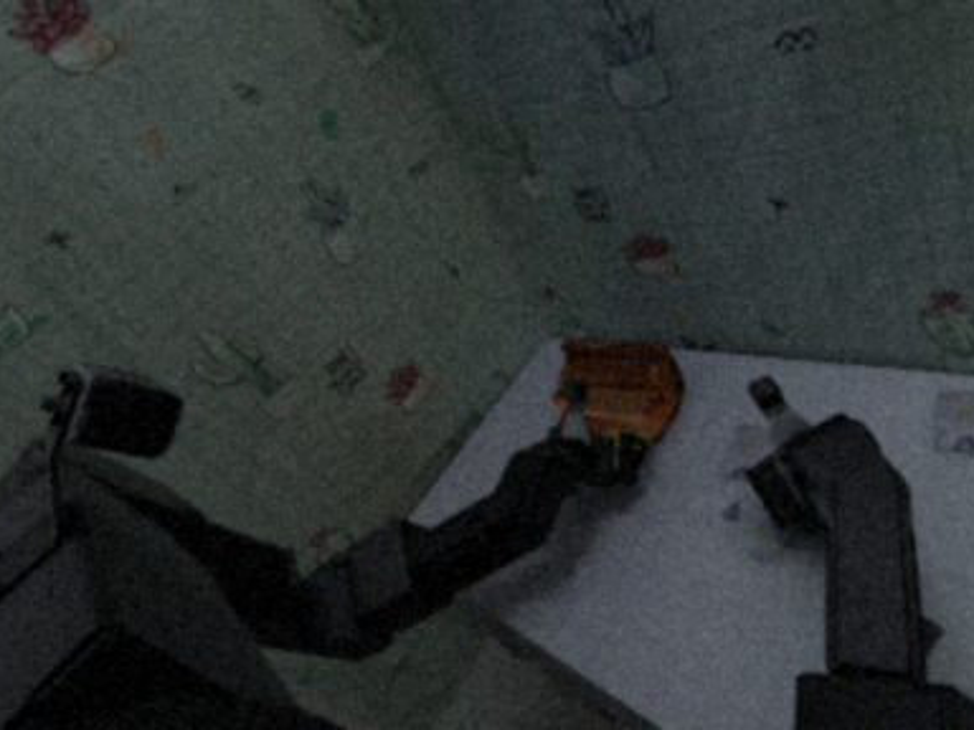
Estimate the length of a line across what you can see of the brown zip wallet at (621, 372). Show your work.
True size ≈ 12.8 cm
Opposite edges: (619, 428), (623, 342)
Size in pixels = √((623 - 619)² + (428 - 342)²) = 86 px
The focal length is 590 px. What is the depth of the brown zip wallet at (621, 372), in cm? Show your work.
Depth = focal length × true size / size in pixels = 590 × 12.8 / 86 = 87.8 cm
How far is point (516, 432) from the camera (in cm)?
103.2
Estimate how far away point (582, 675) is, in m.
0.645
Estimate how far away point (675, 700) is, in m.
0.578
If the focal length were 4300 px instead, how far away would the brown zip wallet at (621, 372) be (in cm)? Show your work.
Depth = focal length × true size / size in pixels = 4300 × 12.8 / 86 = 640.0 cm
